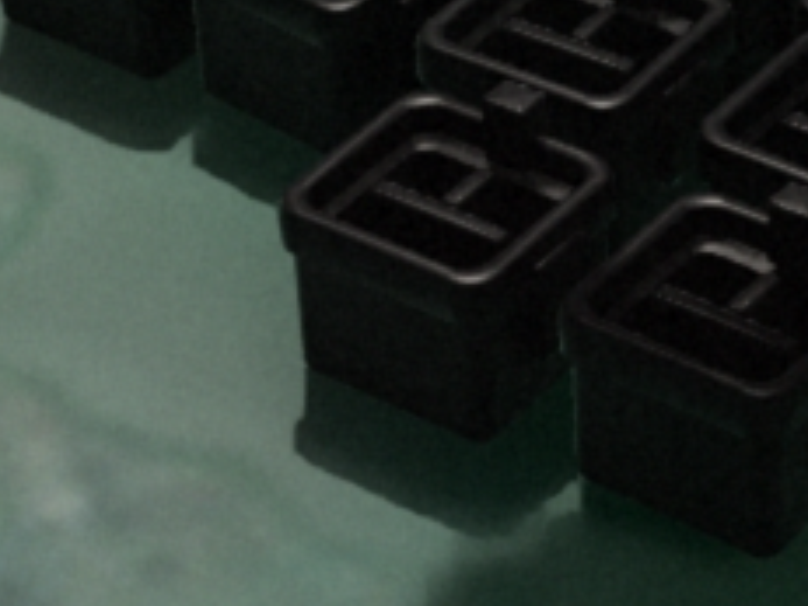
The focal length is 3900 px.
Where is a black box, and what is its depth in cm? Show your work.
Pixel: (431, 306)
Edge pixels: (375, 399), (515, 84)
Size in pixels = √((515 - 375)² + (399 - 84)²) = 345 px
True size ≈ 3.9 cm
Distance from the camera = focal length × true size / size in pixels = 3900 × 3.9 / 345 = 44.1 cm
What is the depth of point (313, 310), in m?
0.442
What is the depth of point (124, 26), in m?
0.489
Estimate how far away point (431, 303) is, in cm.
42.7
